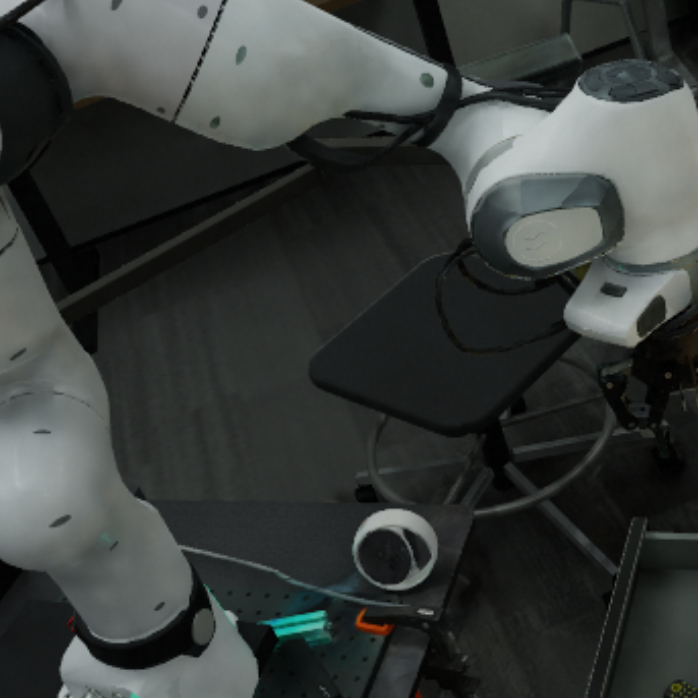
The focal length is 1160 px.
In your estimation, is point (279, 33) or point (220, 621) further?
point (220, 621)

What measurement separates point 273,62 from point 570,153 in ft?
0.697

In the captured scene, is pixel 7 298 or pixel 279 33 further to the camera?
pixel 7 298

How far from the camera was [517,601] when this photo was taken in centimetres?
217.7

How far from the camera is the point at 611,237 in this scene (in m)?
0.828

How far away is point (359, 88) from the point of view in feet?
2.886

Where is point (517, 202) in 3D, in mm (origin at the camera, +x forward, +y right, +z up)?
(817, 118, 102)

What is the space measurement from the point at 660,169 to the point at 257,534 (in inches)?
30.96

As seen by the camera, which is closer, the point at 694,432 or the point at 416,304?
the point at 416,304

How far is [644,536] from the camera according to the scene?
1323 mm

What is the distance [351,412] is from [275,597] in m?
1.543

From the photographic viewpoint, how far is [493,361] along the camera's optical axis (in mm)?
1971

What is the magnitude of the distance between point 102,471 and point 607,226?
0.437 metres

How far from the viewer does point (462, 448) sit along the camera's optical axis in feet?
8.523

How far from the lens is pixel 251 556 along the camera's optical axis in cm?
139.8

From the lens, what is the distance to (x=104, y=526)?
36.26 inches

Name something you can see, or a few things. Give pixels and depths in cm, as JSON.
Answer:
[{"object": "white vr controller", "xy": [373, 546], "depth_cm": 127.0}, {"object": "stool", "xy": [414, 349], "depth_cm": 207.6}]

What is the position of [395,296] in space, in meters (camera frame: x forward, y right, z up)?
(2.241, 0.091, 0.101)
